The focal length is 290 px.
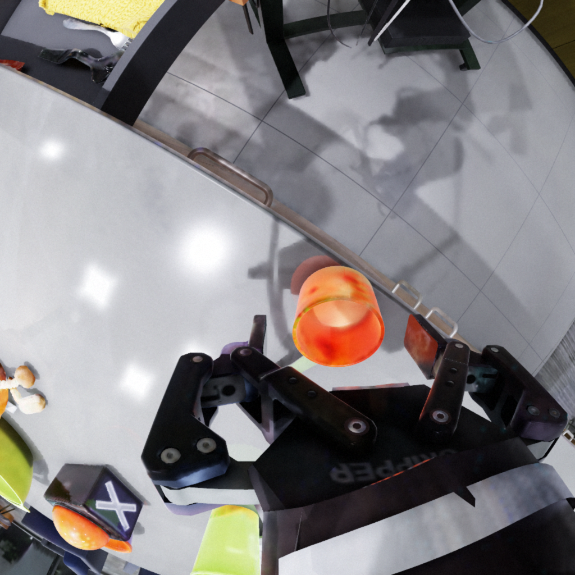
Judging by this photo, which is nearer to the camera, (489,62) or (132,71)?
(132,71)

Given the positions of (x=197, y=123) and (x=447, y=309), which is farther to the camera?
(x=447, y=309)

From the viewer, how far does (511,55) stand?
797 mm

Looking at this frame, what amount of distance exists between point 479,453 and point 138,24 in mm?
438

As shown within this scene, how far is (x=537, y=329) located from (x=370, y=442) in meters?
1.882

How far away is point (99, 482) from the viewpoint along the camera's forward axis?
10.45 inches

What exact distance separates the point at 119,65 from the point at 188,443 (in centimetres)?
33.3

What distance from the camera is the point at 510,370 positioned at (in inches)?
3.69

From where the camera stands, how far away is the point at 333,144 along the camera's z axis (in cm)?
99.8

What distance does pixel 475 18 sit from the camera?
75.1 cm

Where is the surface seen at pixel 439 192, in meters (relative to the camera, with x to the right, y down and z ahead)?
(0.627, -0.392, 1.046)

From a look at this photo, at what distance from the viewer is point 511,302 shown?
1201mm

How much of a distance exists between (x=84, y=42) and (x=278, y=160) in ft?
2.739

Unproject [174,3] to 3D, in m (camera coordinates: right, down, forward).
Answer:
(-0.116, -0.291, 0.181)

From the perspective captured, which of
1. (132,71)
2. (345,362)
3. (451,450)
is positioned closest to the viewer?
(451,450)

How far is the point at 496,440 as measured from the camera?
65mm

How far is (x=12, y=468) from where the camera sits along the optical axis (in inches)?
9.36
